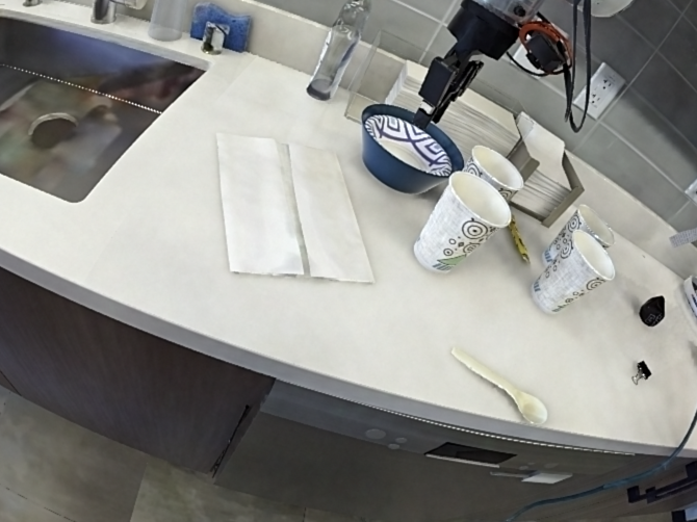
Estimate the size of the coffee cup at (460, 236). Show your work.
Physical size ~ 13.2 cm
Edge pixels: (441, 274), (488, 183)
Size in pixels = sqrt((488 - 441)**2 + (274 - 183)**2) = 102 px
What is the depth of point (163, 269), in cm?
37.1
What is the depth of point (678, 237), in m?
0.834
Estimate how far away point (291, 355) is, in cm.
37.4
